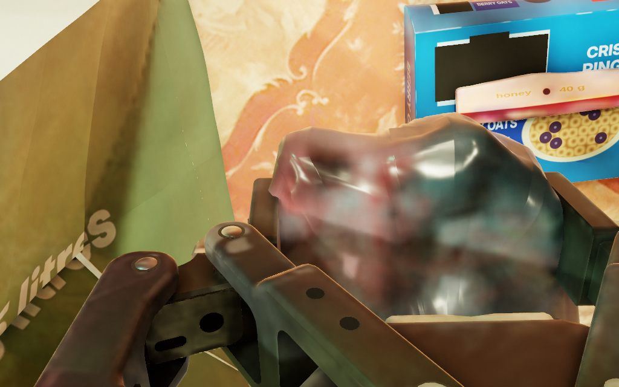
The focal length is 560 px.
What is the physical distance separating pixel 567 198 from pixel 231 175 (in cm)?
33.7

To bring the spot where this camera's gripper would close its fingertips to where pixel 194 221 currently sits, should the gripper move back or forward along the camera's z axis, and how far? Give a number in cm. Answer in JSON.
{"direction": "forward", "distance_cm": 24.9}

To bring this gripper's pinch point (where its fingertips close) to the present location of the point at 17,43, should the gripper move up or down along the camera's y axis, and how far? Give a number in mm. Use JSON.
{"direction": "up", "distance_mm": 50}

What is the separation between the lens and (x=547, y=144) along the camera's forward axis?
1.443ft

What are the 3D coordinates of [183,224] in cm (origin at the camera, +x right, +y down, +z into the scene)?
(-9.2, 2.3, 40.9)

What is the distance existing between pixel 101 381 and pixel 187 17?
356 mm

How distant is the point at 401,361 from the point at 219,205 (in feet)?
1.248

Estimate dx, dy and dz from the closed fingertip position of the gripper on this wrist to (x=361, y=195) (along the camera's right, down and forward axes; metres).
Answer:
(-0.015, 0.001, -0.035)

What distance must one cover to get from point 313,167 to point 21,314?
22.1 cm

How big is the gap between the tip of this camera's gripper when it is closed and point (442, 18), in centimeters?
27.3

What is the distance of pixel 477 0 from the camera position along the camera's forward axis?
42.4cm

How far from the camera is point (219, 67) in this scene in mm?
420

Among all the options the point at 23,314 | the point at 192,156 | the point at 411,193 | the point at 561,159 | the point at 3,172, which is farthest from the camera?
the point at 561,159

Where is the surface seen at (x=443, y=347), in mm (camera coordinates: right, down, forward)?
(22, 25, 92)

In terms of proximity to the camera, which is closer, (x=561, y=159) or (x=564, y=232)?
(x=564, y=232)

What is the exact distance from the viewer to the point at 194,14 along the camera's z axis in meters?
0.404

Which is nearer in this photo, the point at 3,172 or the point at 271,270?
the point at 271,270

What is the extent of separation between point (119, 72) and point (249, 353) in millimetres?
242

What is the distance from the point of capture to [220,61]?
0.418 meters

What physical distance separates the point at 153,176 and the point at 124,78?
78 mm

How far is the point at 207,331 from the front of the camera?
11.8cm

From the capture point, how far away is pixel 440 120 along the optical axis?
145 mm

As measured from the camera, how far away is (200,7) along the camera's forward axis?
15.83 inches

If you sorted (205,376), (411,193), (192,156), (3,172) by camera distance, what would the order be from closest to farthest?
(411,193) → (3,172) → (205,376) → (192,156)

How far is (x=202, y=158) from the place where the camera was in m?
0.426

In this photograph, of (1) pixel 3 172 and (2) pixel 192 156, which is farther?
(2) pixel 192 156

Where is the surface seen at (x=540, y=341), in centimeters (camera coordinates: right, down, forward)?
(3.8, 2.5, 9.3)
